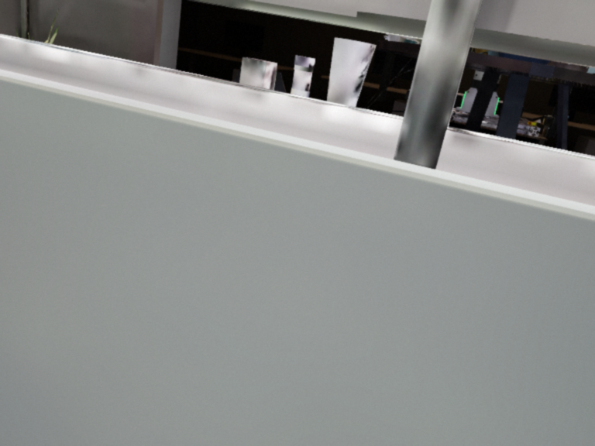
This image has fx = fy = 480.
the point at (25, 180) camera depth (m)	0.801
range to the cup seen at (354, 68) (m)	0.823
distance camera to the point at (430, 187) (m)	0.593
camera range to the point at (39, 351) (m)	0.902
